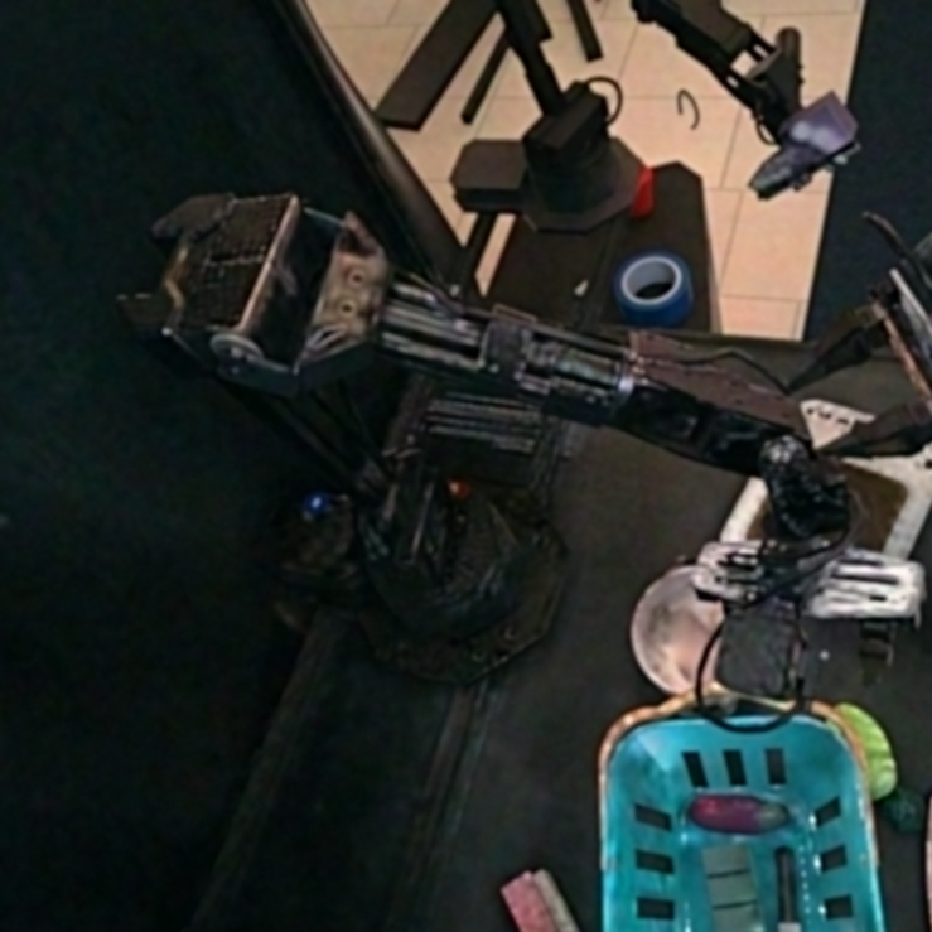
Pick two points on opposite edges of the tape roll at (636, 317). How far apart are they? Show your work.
True span ≈ 9.9 cm
Edges: (616, 297), (689, 285)
Span in the image = sqrt((689 - 616)^2 + (297 - 285)^2) = 74 px
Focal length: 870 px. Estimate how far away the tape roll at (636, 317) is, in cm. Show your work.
Distance = focal length * true span / span in the image = 870 * 9.9 / 74 = 116.4 cm
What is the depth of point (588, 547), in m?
0.852
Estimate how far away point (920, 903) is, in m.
0.657
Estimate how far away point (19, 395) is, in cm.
59.8
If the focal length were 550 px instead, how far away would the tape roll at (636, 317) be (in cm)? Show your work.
Distance = focal length * true span / span in the image = 550 * 9.9 / 74 = 73.6 cm
